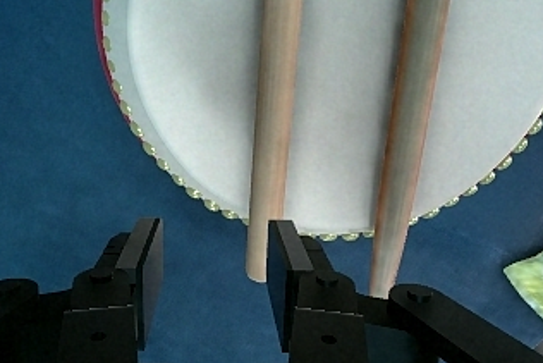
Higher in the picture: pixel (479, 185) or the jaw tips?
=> Pixel (479, 185) is higher in the picture.
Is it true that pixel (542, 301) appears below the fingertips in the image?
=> Yes.
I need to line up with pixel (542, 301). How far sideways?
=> Around 24.9 cm right.
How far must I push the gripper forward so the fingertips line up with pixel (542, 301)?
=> 21.2 cm more.
